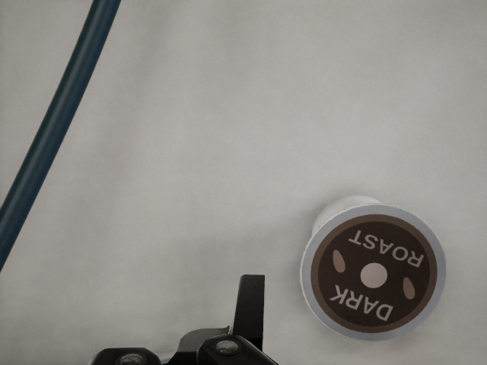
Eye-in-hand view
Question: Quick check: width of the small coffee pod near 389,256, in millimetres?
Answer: Approximately 50 mm.

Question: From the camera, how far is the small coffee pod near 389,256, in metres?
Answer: The depth is 0.198 m.

